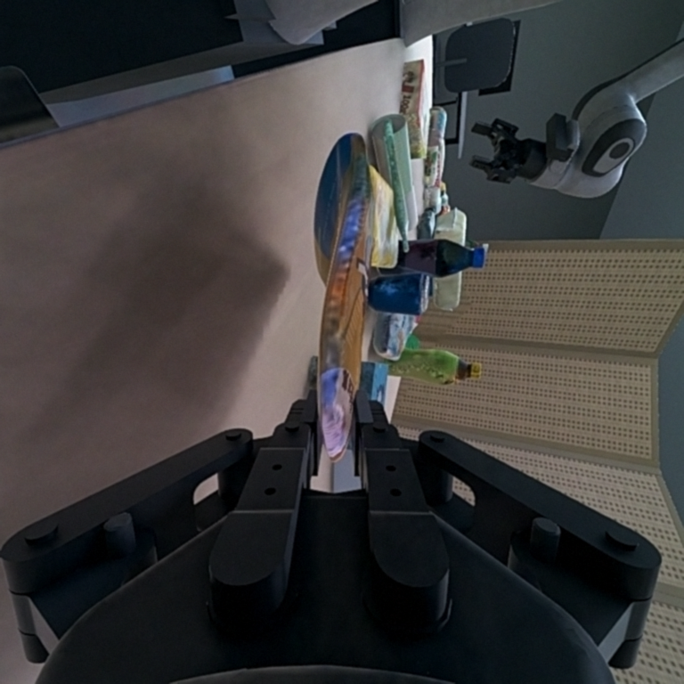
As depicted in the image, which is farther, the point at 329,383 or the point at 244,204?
the point at 244,204

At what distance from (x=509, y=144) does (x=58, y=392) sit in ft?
2.899

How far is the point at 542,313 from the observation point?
4.806ft

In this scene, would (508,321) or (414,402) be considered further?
(414,402)

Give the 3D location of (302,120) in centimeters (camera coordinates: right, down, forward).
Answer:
(-3.3, -18.4, 27.1)

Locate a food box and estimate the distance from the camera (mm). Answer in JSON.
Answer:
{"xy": [410, 98], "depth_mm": 594}

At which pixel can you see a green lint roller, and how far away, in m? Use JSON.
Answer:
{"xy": [395, 150], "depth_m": 0.445}

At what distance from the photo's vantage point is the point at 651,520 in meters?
1.215

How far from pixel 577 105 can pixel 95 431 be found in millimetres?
1010

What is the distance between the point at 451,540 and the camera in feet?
0.218

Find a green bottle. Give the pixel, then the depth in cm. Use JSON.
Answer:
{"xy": [410, 362], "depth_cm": 63.9}

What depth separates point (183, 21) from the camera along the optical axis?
20.3 centimetres

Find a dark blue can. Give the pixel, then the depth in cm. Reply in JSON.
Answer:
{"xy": [402, 289], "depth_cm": 47.7}

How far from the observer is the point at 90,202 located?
0.410 feet

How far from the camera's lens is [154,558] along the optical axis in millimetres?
73

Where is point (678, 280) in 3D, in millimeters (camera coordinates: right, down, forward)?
(1264, -229, 1226)

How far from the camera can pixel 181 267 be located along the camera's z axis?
168mm

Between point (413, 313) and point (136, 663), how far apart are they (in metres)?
0.477

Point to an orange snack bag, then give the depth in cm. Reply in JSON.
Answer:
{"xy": [354, 223], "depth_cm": 13.9}

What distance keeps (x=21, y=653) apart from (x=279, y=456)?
132 mm

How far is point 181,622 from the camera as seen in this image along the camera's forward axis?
0.050 meters

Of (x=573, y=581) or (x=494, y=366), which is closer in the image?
(x=573, y=581)
